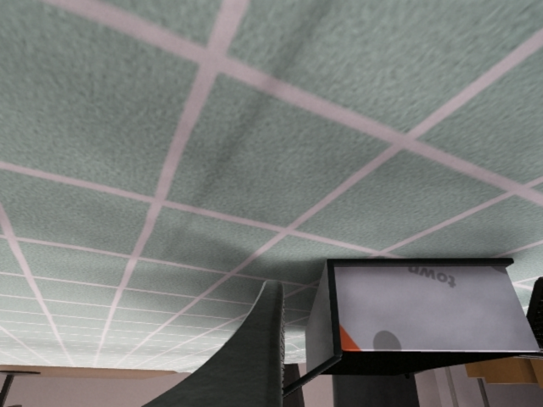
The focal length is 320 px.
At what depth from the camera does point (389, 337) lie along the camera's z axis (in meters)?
0.108

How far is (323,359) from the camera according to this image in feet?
0.435

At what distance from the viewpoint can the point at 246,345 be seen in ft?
0.237

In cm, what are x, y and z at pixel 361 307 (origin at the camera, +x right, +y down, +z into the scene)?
(3.2, 3.6, 11.4)

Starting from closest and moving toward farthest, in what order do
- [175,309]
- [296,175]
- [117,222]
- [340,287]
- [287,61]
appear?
[287,61] → [296,175] → [117,222] → [340,287] → [175,309]

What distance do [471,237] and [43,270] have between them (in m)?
0.165

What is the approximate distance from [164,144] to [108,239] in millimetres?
58

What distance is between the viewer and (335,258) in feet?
0.397

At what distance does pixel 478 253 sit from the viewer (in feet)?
0.378

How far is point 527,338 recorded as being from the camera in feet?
0.349

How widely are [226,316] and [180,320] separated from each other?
3.7 cm

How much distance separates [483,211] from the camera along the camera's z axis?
0.089 metres

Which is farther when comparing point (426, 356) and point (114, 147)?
point (426, 356)

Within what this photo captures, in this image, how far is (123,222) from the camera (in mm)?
97

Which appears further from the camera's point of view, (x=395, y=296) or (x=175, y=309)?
(x=175, y=309)

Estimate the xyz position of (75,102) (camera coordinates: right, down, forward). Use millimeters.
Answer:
(-34, -18, 57)

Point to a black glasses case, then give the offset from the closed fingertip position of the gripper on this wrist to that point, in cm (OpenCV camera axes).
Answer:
[381, 334], offset (-1.1, 0.9, -0.6)
